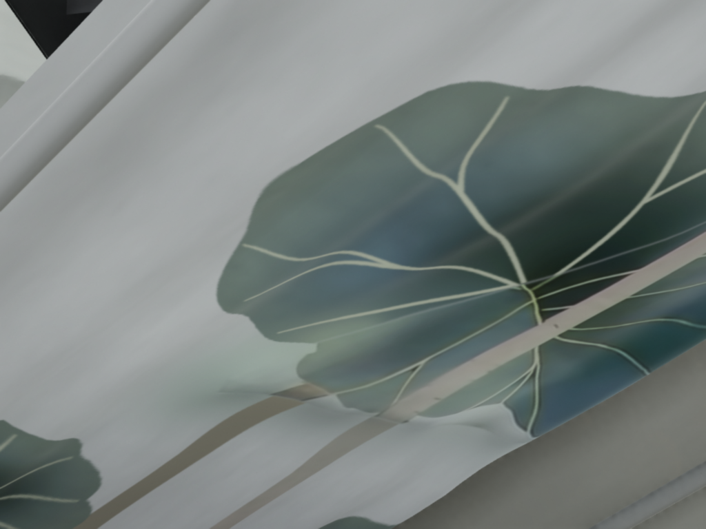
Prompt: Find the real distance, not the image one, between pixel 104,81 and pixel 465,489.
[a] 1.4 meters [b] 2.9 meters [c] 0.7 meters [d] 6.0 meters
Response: a

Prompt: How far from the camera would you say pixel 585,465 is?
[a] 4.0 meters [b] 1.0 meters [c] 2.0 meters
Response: c

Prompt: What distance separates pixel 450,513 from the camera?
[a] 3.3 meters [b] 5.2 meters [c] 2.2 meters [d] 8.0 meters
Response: c

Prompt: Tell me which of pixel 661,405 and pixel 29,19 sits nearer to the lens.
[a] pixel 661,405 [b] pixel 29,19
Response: b

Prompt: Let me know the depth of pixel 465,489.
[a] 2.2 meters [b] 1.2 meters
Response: a

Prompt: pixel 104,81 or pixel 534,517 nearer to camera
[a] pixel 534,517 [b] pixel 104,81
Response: b

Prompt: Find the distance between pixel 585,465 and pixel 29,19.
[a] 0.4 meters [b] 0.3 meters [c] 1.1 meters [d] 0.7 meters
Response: c

